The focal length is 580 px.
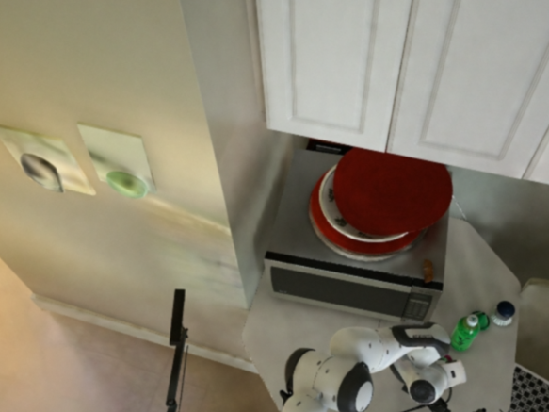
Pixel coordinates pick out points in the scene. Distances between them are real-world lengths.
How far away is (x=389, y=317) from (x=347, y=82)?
907mm

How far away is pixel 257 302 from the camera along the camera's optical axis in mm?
2061

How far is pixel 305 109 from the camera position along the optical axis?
1487mm

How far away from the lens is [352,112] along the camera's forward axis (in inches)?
56.82

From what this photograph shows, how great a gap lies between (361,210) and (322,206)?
0.395 feet

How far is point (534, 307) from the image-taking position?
6.730ft

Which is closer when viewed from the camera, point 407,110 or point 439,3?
point 439,3

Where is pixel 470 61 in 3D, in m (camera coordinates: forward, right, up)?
(1.212, 0.409, 0.301)

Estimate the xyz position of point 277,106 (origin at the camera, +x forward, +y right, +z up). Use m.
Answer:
(1.507, 0.007, 0.260)

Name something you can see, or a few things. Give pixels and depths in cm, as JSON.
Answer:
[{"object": "green tea bottle", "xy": [464, 340], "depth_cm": 184.1}, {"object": "silver microwave", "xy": [332, 279], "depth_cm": 181.9}]

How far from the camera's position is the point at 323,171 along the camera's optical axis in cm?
198.9

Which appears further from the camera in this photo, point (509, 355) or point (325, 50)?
point (509, 355)

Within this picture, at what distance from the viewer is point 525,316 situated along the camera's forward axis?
2.099 metres

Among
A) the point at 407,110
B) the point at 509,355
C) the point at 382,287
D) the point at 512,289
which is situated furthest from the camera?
the point at 512,289

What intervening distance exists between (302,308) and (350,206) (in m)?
0.443

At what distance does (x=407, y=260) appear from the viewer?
1.783 meters

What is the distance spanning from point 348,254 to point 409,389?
44.0 centimetres

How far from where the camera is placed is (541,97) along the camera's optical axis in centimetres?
123.3
